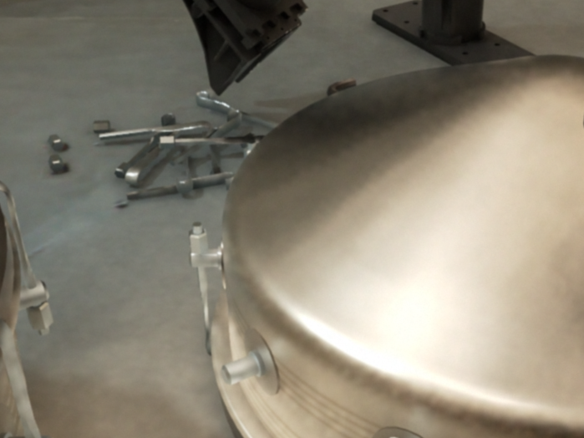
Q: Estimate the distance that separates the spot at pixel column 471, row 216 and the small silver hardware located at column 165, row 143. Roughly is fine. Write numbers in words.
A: Thirty-nine centimetres.
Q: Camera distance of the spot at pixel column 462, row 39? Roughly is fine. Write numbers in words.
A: Ninety-six centimetres.
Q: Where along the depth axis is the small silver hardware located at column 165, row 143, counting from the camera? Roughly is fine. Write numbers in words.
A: Seventy-eight centimetres.
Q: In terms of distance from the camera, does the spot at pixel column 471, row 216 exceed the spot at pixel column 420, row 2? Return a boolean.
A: False
